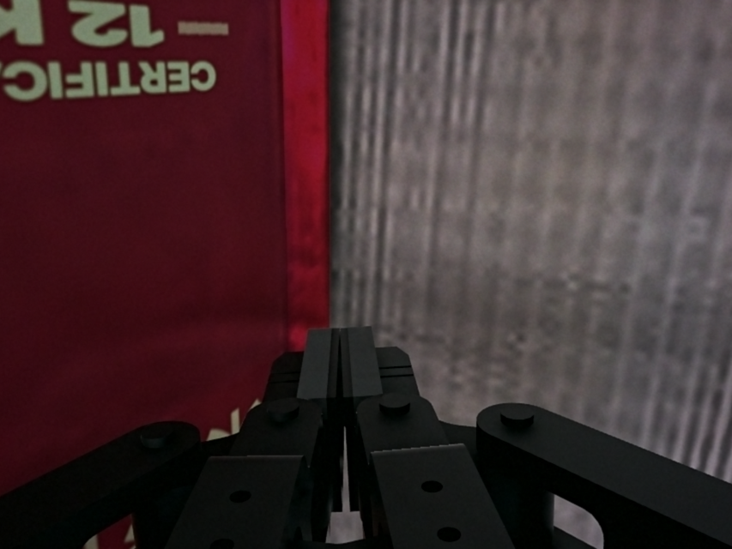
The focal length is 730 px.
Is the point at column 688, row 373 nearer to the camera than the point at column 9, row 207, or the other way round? point at column 9, row 207
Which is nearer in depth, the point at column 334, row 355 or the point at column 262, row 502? point at column 262, row 502
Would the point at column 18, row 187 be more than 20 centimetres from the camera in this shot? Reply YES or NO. NO
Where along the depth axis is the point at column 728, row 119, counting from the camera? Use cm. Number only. 16.3
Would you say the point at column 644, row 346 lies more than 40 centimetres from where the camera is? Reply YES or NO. NO
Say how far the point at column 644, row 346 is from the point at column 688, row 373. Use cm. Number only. 1.2
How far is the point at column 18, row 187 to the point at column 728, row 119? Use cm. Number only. 14.5
